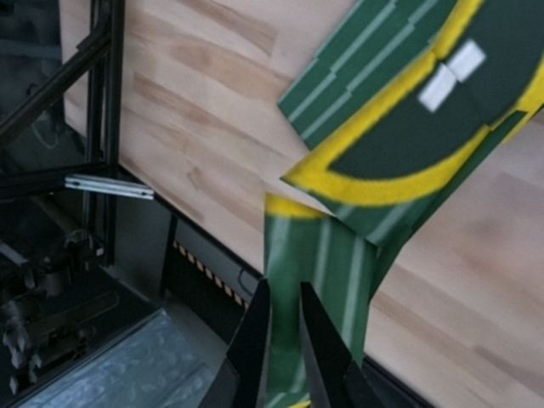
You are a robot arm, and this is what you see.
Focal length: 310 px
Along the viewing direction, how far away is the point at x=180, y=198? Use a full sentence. The distance between the lens and the point at x=180, y=198 is 53.0 centimetres.
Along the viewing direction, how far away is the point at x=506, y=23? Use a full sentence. The distance between the lens and the point at x=506, y=23 is 14.1 centimetres.
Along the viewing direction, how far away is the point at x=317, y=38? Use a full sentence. The distance between the lens and the point at x=317, y=38 is 32.4 centimetres.
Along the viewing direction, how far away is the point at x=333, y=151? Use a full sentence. The distance between the lens and the point at x=333, y=151 is 14.6 centimetres.
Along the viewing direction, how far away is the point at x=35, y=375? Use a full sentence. The distance between the lens and the point at x=35, y=375 is 51.6 centimetres.
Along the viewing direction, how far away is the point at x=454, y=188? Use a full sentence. The distance between the lens and the point at x=454, y=188 is 15.9 centimetres.
